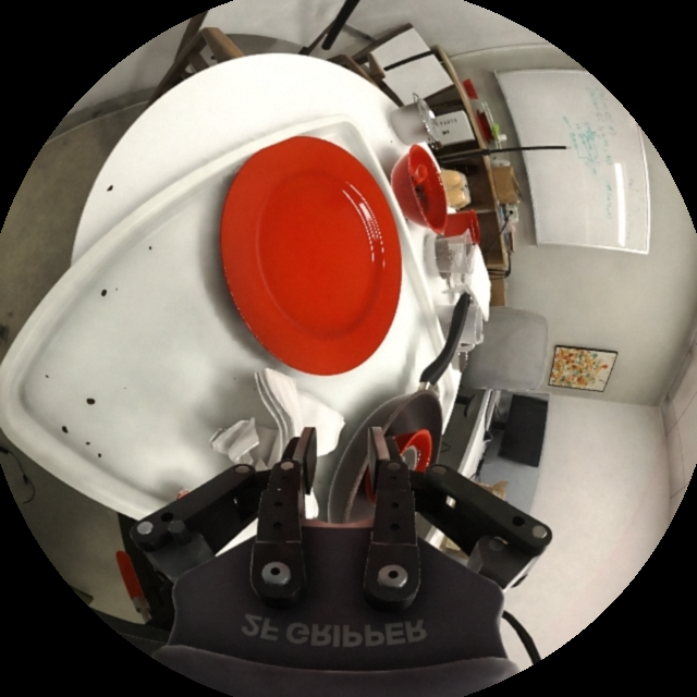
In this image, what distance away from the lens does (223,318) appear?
0.598 feet

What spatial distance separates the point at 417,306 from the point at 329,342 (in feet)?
0.797

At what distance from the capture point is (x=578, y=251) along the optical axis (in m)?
1.108

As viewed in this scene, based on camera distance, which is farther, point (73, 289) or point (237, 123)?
point (237, 123)

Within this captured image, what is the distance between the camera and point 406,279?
402 mm

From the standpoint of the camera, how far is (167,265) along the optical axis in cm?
14.1

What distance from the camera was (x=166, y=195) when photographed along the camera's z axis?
0.111 metres

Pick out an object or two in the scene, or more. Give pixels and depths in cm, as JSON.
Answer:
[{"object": "metal cooking pot", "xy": [410, 135], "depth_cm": 34.9}, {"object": "red plate", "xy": [337, 270], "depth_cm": 27.0}, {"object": "translucent container", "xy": [454, 254], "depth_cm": 42.2}]

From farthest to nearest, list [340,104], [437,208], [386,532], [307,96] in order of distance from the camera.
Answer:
[437,208], [340,104], [307,96], [386,532]

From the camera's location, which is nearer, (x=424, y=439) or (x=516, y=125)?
(x=424, y=439)

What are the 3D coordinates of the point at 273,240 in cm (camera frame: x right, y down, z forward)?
(-6.6, -9.6, 20.4)

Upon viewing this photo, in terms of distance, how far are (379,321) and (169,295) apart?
0.240 m

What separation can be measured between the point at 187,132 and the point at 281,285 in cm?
17.1

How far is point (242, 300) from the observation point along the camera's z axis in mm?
170

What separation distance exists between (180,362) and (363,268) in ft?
0.766

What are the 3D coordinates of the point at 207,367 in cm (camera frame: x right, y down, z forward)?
(-10.9, 1.5, 17.5)

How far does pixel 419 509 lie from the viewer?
0.287ft

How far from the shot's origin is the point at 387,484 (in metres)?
0.084
